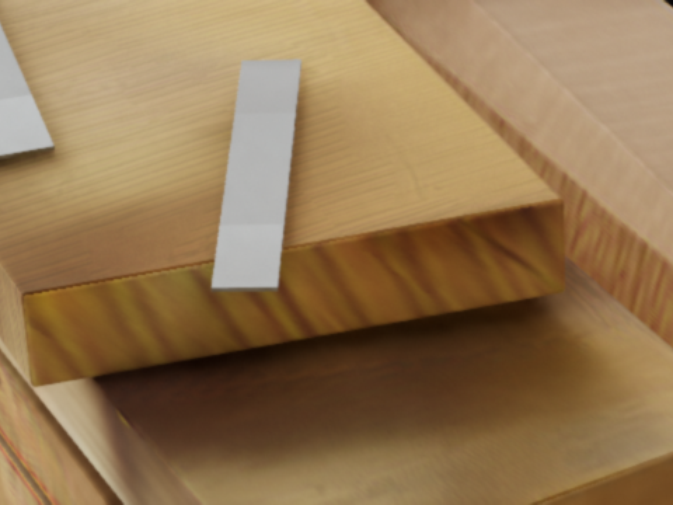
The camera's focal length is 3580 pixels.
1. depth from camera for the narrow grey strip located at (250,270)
About 4.0 ft.
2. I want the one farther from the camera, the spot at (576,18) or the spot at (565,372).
The spot at (576,18).
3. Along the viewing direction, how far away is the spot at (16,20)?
About 4.6 ft.
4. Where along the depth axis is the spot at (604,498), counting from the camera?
About 3.9 ft.
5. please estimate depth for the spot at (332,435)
About 4.0 ft.
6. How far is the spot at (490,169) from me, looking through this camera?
About 4.2 ft.
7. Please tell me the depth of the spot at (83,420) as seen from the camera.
About 4.2 ft.
